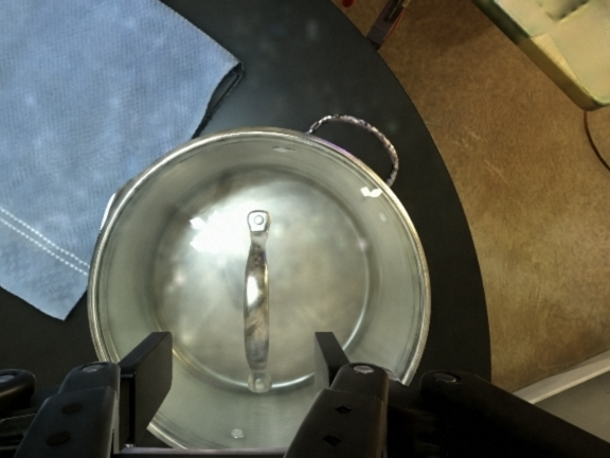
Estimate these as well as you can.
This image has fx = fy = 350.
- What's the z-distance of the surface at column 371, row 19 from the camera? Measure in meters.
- Close to 1.152 m.
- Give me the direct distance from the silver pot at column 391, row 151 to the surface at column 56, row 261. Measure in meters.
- Straight line: 0.343 m.
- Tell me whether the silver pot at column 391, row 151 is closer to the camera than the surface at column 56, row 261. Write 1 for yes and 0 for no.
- 1
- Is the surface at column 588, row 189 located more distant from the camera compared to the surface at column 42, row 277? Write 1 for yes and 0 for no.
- 1
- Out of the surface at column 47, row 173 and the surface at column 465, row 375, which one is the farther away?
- My answer is the surface at column 47, row 173.
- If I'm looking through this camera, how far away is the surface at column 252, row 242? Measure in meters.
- The camera is 0.213 m from the surface at column 252, row 242.
